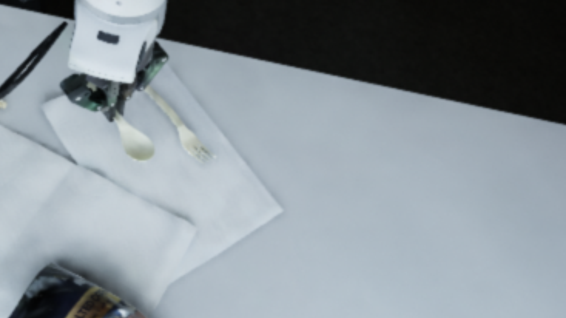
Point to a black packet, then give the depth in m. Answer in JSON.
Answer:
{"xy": [74, 306], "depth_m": 0.746}

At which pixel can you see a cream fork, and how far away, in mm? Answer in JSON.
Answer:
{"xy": [195, 144], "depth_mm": 948}

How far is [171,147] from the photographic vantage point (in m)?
0.94

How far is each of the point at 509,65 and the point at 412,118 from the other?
1.45m

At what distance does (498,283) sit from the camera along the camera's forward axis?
3.204ft

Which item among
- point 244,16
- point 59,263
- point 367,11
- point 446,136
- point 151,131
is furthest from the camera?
point 367,11

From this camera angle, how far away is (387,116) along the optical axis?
1.06m

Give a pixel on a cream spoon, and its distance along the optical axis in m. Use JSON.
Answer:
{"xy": [139, 144], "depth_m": 0.888}

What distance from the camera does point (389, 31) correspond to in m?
2.32

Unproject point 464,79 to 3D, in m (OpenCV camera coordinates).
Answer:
(0.577, -0.251, 2.305)

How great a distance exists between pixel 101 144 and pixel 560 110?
1.84 meters

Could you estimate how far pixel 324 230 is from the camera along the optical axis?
94.3 centimetres

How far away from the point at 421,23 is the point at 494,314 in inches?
61.82

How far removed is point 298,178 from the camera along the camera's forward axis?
972 millimetres

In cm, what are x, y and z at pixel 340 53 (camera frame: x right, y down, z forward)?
(17.4, -32.1, 221.6)

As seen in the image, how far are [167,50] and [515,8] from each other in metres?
1.84

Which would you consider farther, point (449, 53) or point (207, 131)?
point (449, 53)

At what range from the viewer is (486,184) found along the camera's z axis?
3.457 ft

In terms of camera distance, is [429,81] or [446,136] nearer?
[446,136]

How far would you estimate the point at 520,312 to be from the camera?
3.160ft
